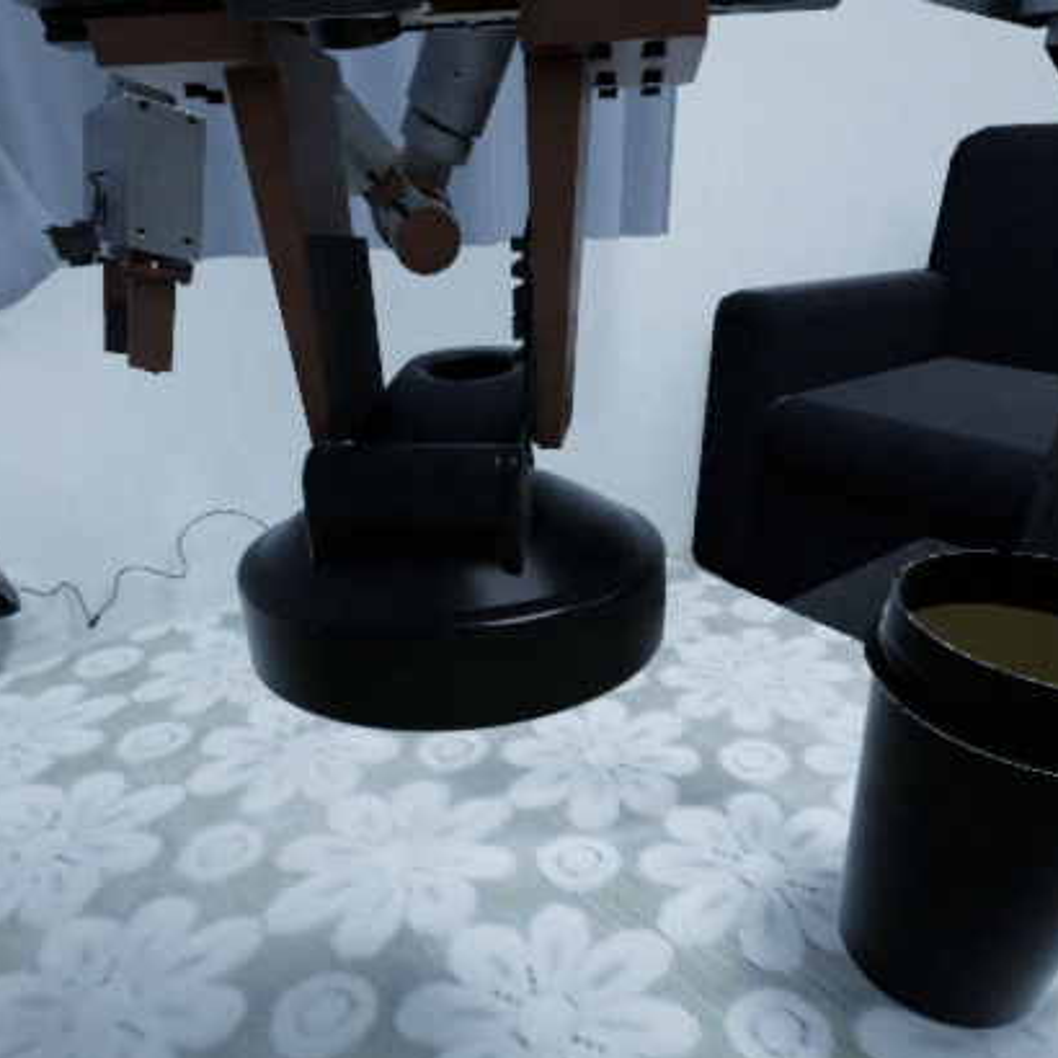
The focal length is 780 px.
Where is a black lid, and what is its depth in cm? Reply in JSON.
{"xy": [489, 602], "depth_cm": 13.3}
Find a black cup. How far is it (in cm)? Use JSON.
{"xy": [976, 852], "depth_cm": 20.8}
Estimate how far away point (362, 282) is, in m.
0.154
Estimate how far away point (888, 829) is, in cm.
22.9
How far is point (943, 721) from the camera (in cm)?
19.7
